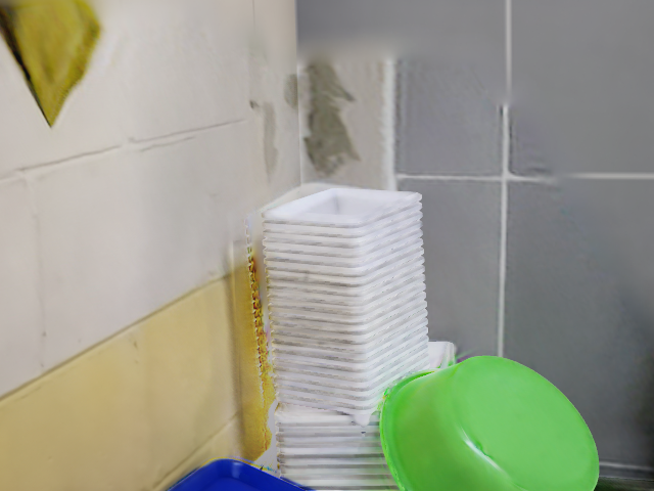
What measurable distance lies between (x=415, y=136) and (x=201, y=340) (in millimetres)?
504

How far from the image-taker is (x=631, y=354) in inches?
71.76

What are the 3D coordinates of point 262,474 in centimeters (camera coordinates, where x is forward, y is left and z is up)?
(160.0, 8.5, -30.0)

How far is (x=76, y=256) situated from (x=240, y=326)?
48.1 centimetres

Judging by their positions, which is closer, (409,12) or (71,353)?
(71,353)

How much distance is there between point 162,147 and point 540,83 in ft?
2.057

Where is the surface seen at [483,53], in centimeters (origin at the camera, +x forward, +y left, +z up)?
(180.4, -23.2, 28.4)

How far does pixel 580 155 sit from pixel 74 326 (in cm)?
86.0

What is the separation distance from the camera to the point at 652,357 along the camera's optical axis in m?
1.814

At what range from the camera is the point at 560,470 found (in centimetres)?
150.0

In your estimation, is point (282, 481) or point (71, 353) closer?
point (71, 353)

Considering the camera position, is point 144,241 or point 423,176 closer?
point 144,241

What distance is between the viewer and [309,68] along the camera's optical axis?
6.191 ft

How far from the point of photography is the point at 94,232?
50.55 inches

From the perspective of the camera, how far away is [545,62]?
178.1cm

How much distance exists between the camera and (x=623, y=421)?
1.845m

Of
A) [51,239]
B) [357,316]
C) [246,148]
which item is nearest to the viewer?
[51,239]

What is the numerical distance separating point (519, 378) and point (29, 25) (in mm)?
788

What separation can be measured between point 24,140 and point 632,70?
95.1 cm

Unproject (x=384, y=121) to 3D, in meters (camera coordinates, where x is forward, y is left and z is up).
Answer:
(1.867, -0.089, 0.190)

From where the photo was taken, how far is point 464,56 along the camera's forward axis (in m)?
1.814

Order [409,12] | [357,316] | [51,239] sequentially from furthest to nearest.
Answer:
[409,12] → [357,316] → [51,239]

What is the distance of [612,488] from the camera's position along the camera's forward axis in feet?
5.984
